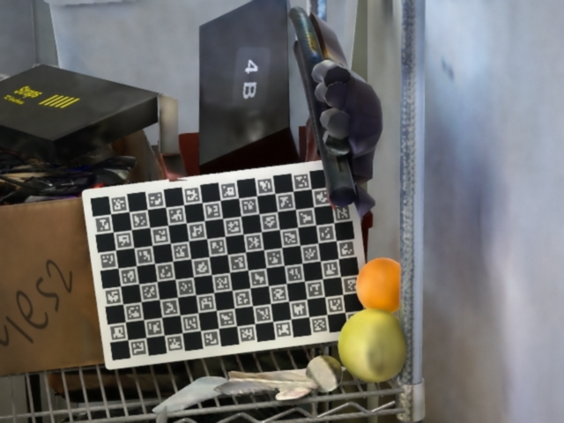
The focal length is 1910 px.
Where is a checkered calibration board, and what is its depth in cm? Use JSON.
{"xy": [281, 288], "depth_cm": 212.5}
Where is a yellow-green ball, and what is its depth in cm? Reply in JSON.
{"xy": [377, 359], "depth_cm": 207.6}
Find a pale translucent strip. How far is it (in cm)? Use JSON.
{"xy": [181, 402], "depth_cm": 208.0}
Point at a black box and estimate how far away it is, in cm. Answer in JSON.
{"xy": [58, 131], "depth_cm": 214.5}
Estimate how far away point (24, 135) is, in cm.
217.0
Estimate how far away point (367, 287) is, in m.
2.097
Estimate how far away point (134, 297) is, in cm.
211.8
